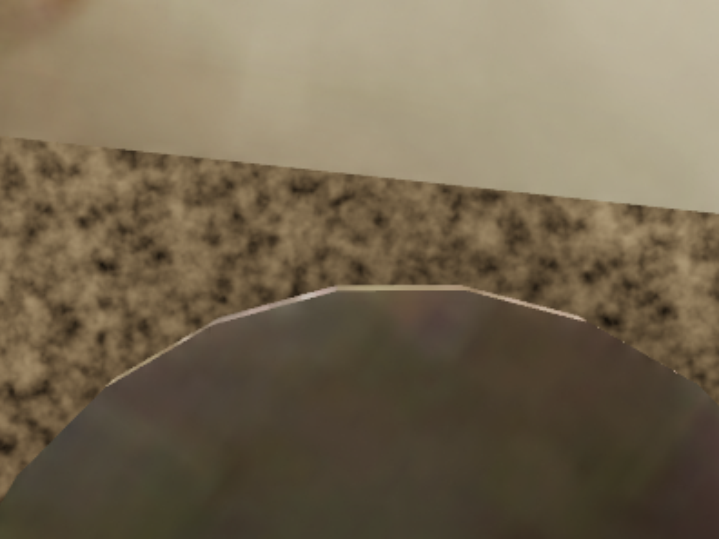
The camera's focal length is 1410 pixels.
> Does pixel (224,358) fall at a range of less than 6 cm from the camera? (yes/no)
no
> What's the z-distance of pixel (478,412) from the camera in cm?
12.9
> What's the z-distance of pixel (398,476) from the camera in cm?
12.9
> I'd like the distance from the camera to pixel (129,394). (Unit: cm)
12.9
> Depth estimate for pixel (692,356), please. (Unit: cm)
17.8
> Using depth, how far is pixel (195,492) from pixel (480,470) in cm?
2.6
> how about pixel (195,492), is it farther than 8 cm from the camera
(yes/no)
yes
